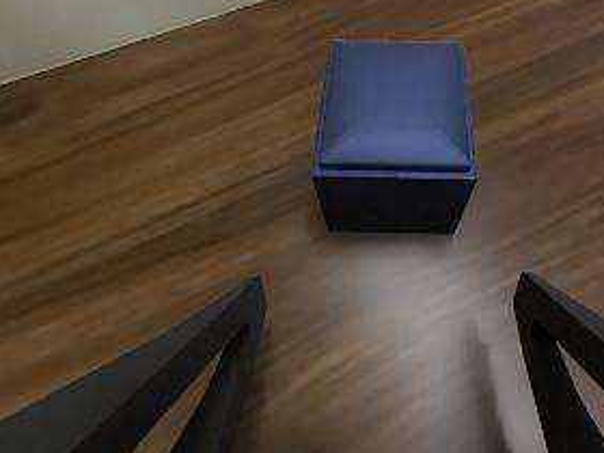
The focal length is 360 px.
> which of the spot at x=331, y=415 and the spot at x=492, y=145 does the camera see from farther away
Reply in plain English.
Ranking the spot at x=331, y=415 and the spot at x=492, y=145 by depth, the farther comes out as the spot at x=492, y=145.
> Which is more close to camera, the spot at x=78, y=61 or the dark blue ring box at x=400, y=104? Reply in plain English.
Between the dark blue ring box at x=400, y=104 and the spot at x=78, y=61, the nearer to the camera turns out to be the dark blue ring box at x=400, y=104.
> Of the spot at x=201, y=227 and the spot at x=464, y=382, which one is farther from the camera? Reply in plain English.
Given the spot at x=464, y=382 and the spot at x=201, y=227, the farther one from the lens is the spot at x=201, y=227.
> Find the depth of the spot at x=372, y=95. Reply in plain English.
The image puts the spot at x=372, y=95 at a depth of 12.7cm.
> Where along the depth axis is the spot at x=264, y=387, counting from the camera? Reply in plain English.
Measured from the camera, the spot at x=264, y=387 is 14.7cm away.
